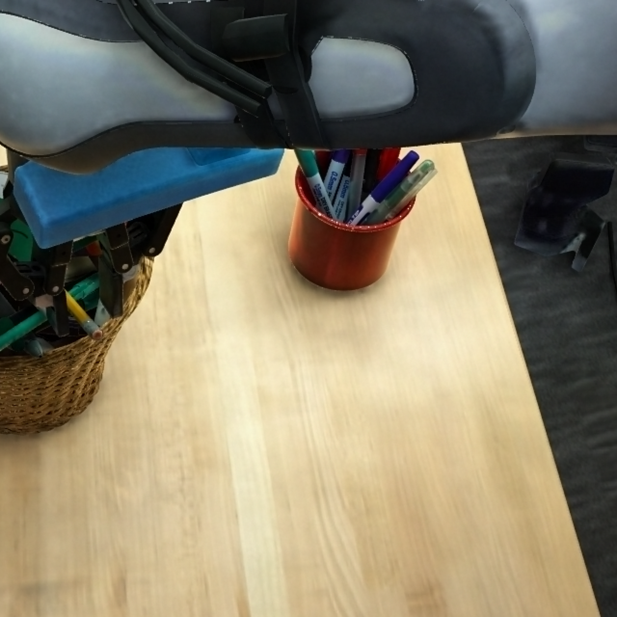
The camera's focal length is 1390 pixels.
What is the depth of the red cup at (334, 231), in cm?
105.6
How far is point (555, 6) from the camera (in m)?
0.447
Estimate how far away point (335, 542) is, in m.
0.948
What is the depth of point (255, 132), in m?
0.512
